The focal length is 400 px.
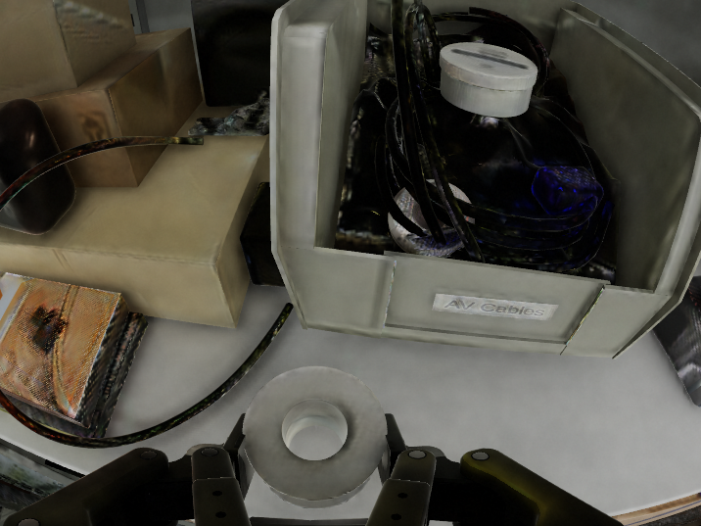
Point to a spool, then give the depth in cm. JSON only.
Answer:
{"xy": [346, 398], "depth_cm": 13.8}

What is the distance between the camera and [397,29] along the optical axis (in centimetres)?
15.3

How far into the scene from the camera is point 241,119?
0.923ft

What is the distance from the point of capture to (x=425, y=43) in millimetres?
241

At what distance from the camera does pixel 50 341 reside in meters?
0.19

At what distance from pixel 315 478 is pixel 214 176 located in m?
0.19

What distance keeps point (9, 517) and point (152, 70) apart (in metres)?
0.27

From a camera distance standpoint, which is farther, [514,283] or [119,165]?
[119,165]

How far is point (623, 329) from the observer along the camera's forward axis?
0.18m

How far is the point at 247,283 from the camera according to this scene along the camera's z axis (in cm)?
25.8

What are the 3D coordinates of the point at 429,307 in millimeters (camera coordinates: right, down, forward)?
(38, 21, 185)

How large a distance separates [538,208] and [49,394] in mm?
290

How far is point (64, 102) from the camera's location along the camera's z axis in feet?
0.60

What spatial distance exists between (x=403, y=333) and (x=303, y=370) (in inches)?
2.69

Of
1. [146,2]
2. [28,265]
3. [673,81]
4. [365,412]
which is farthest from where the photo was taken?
[146,2]

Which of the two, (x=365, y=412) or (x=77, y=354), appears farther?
(x=77, y=354)

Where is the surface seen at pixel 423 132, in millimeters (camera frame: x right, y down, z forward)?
(34, -60, 175)

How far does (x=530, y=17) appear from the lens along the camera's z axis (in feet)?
0.91
